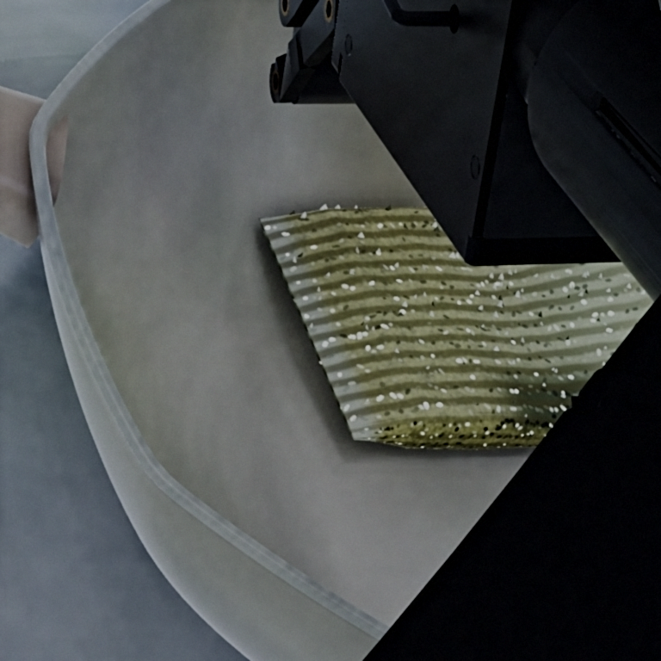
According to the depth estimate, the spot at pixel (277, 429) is 656 mm from the camera.
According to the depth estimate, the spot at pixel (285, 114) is 701 mm from the camera.
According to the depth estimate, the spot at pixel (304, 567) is 620 mm from the camera.
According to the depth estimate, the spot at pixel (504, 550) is 244 mm from the camera.
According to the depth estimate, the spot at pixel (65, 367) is 685 mm from the camera.
